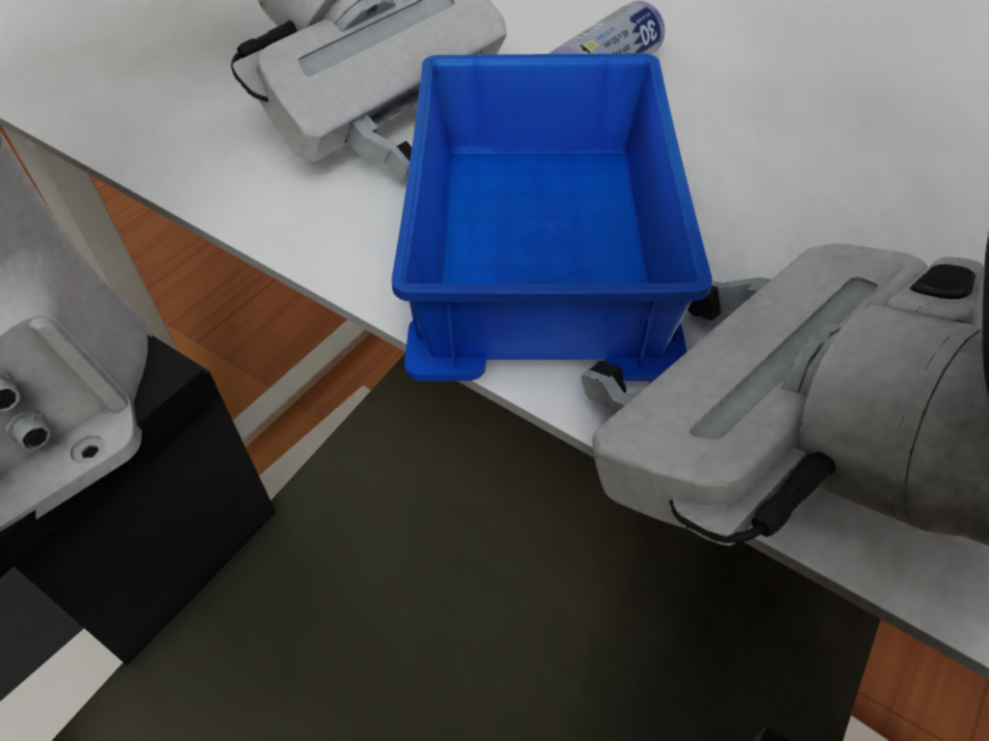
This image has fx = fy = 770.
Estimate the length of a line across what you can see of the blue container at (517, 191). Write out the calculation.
Real size ≈ 16.2 cm
Edge pixels: (401, 217), (696, 217)
Size in the image = 696 - 401 = 295 px
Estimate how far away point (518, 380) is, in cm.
44.5
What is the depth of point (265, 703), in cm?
49.8
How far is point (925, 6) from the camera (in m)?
0.728
